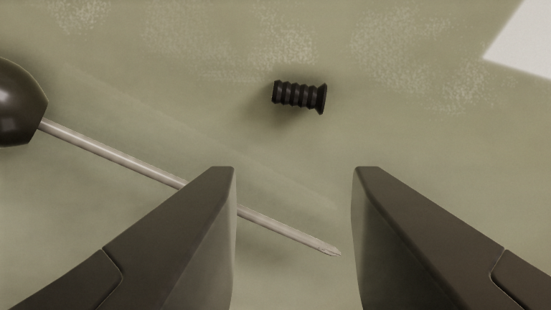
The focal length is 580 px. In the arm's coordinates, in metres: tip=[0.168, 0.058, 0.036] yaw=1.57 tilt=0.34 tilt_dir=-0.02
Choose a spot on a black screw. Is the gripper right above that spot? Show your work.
Black screw: pixel (282, 88)
Spot straight below the gripper: (291, 106)
Error right in the image ≈ -0.002 m
Error up in the image ≈ 0.008 m
Image right, in the arm's axes = (cos(yaw), sin(yaw)) = (cos(1.57), sin(1.57)) = (0.001, 1.000)
Image up, in the arm's axes = (-sin(yaw), cos(yaw)) = (-1.000, 0.001)
Move = error right × image right + error up × image up = -0.002 × (0.001, 1.000) + 0.008 × (-1.000, 0.001) = (-0.008, -0.002) m
Goal = tip + move = (0.168, 0.058) + (-0.008, -0.002) = (0.160, 0.056) m
Length of the move = √((-0.008)² + (-0.002)²) = 0.008 m
Lined up (within 0.02 m)? 0.008 < 0.02, so yes
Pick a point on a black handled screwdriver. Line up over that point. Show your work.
Black handled screwdriver: pixel (22, 90)
Spot straight below the gripper: (291, 106)
Error right in the image ≈ -0.047 m
Error up in the image ≈ 0.012 m
Image right, in the arm's axes = (cos(yaw), sin(yaw)) = (cos(1.57), sin(1.57)) = (0.001, 1.000)
Image up, in the arm's axes = (-sin(yaw), cos(yaw)) = (-1.000, 0.001)
Move = error right × image right + error up × image up = -0.047 × (0.001, 1.000) + 0.012 × (-1.000, 0.001) = (-0.012, -0.047) m
Goal = tip + move = (0.168, 0.058) + (-0.012, -0.047) = (0.156, 0.011) m
Length of the move = √((-0.012)² + (-0.047)²) = 0.049 m
Already lined up (within 0.02 m)? 0.049 ≥ 0.02, so no
